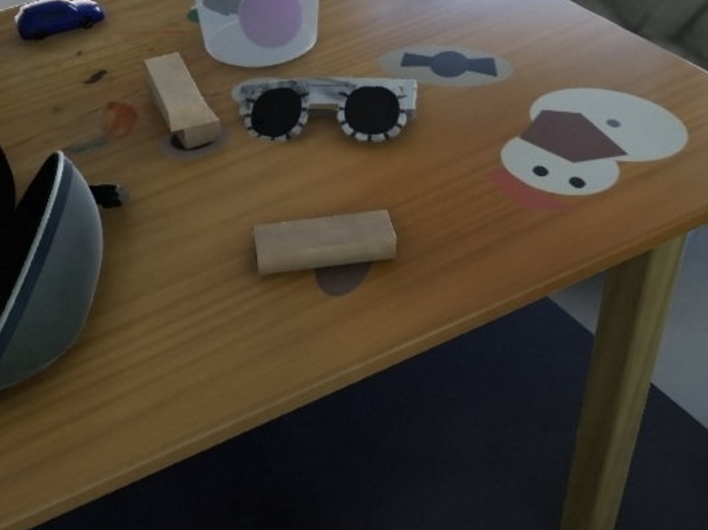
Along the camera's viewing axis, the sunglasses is 56 cm out.
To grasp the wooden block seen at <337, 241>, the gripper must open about 3 cm.
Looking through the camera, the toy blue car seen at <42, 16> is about 70 cm away.
